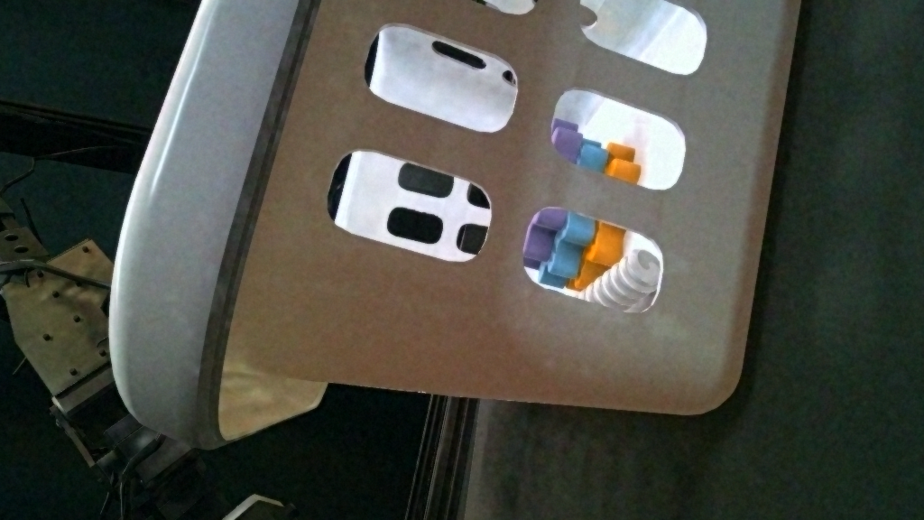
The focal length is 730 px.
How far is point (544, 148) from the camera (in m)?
0.138
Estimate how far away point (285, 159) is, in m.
0.126
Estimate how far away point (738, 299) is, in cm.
14.5
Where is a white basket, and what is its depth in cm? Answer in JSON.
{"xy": [254, 181], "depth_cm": 11.0}
